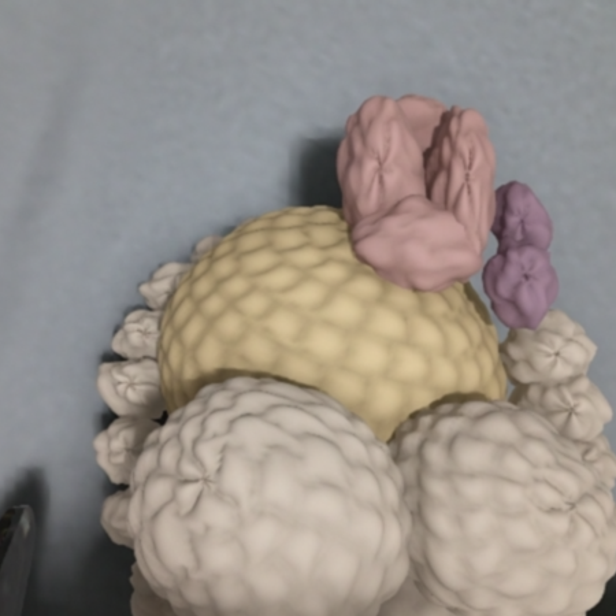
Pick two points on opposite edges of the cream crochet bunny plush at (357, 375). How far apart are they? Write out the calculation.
Real size ≈ 7.1 cm
Edges: (97, 375), (585, 375)
Size in pixels = 585 - 97 = 488 px
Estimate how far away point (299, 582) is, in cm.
10.0
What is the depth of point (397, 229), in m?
0.122
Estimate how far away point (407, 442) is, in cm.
11.6
